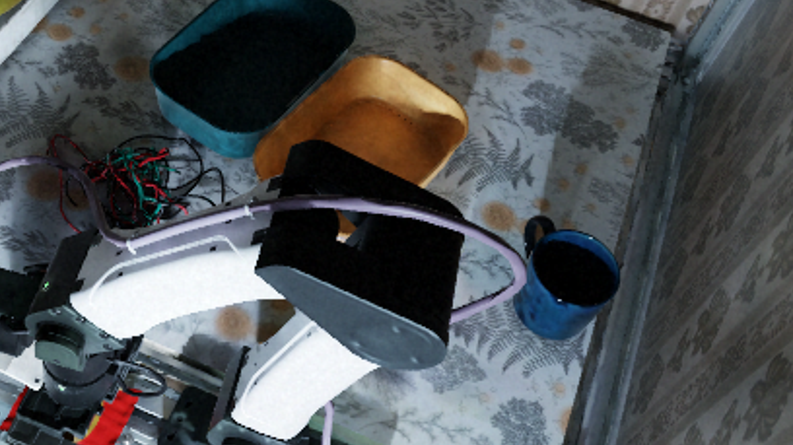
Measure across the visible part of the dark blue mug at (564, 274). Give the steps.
True size ≈ 11.7 cm
Edge pixels: (538, 335), (583, 231)
Size in pixels = √((583 − 538)² + (335 − 231)²) = 113 px
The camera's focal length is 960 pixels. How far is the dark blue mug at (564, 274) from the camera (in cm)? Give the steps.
Depth = focal length × true size / size in pixels = 960 × 11.7 / 113 = 99.4 cm
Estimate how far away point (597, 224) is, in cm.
109.1
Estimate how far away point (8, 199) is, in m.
1.03
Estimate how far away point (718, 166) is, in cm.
103.5
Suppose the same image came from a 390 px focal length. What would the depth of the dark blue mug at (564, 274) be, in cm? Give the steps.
Depth = focal length × true size / size in pixels = 390 × 11.7 / 113 = 40.4 cm
